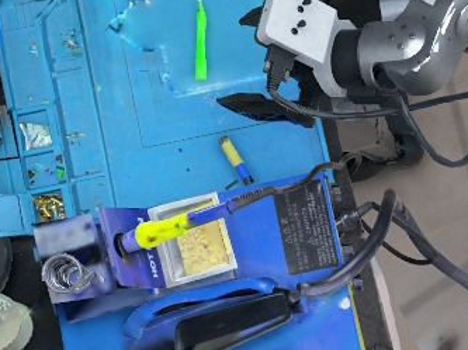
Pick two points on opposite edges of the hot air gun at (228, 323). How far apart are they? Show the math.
Physical span ≈ 11.5 cm
Opposite edges: (174, 348), (299, 292)
Span in pixels = √((299 − 174)² + (348 − 292)²) = 137 px
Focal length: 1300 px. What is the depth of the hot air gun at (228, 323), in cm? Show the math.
Depth = focal length × physical span ÷ span in pixels = 1300 × 11.5 ÷ 137 = 109.1 cm
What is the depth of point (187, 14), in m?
1.339
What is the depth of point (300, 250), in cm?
115.2
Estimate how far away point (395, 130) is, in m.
2.204
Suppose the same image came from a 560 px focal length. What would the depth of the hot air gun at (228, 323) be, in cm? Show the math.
Depth = focal length × physical span ÷ span in pixels = 560 × 11.5 ÷ 137 = 47.0 cm
